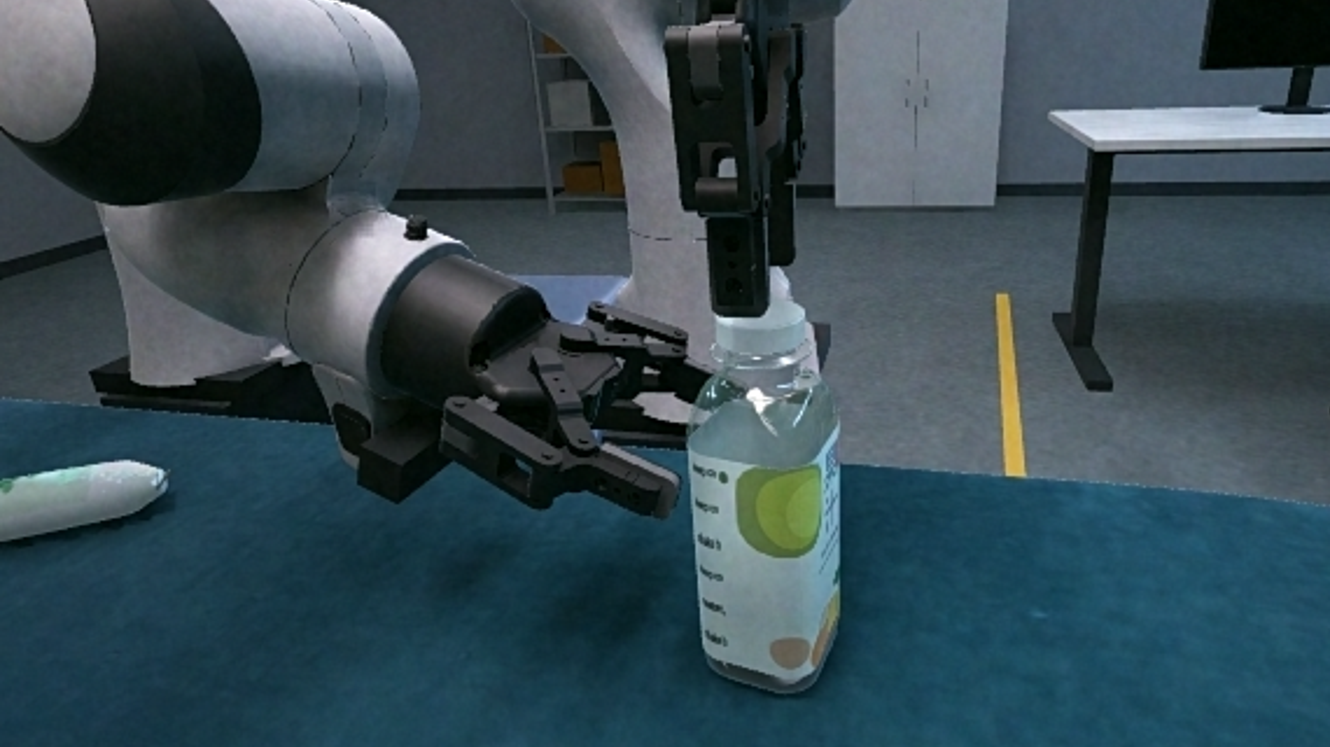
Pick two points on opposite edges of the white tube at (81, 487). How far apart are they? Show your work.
True size ≈ 3.8 cm
Edge pixels: (78, 466), (88, 522)
Apparent size = √((88 − 78)² + (522 − 466)²) = 57 px
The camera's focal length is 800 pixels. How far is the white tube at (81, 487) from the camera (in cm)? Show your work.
Depth = focal length × true size / apparent size = 800 × 3.8 / 57 = 53.3 cm
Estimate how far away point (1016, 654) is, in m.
0.396
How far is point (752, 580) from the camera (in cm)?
35.5
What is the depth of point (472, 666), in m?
0.404
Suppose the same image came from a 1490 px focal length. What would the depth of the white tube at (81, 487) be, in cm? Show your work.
Depth = focal length × true size / apparent size = 1490 × 3.8 / 57 = 99.3 cm
